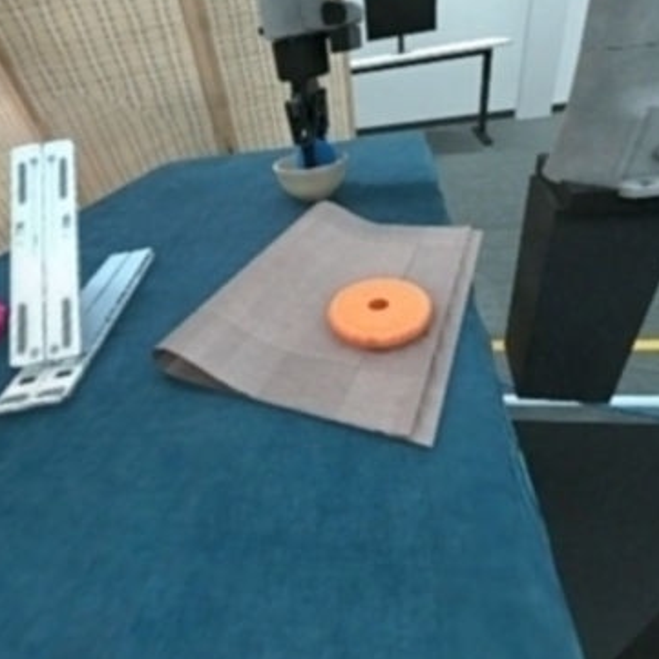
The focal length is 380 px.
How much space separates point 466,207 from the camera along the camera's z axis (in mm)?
2164

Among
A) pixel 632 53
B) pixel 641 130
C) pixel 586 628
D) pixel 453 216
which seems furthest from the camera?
pixel 453 216

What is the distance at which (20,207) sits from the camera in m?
0.350

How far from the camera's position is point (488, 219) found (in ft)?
6.541

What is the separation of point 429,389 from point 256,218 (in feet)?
1.367

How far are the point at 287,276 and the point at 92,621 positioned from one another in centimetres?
27.0

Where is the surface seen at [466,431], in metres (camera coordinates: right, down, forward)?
(0.083, 0.059, 0.233)

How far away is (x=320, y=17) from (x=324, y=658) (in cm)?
57.7

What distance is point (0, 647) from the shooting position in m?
0.185

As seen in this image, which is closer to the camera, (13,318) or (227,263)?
(13,318)

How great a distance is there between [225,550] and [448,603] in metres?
0.108

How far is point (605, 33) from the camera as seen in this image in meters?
0.361

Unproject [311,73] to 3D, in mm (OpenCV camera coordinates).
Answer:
(-23, -343, 468)

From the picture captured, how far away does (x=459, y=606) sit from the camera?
6.71 inches

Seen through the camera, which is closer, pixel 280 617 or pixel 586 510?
pixel 280 617

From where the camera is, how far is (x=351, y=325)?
11.83 inches

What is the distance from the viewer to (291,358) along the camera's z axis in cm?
30.0
